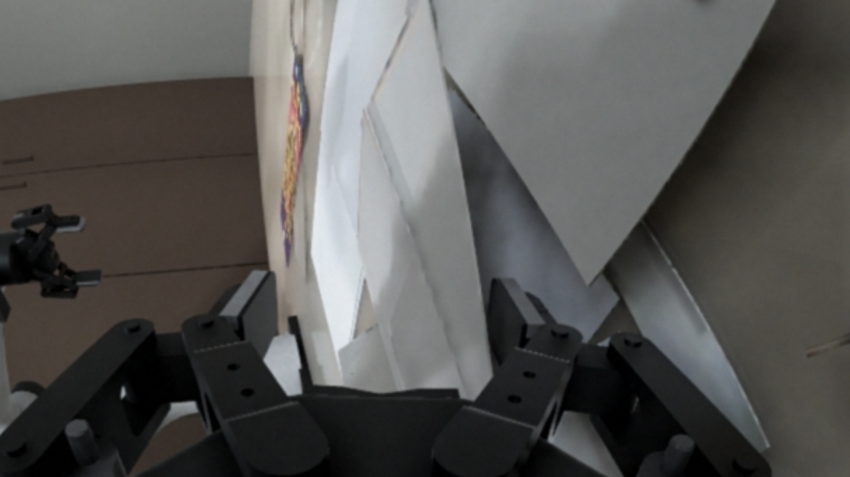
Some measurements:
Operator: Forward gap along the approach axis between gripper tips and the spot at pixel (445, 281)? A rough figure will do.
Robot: 1 cm
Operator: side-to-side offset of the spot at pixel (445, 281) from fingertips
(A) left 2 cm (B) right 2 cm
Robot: B
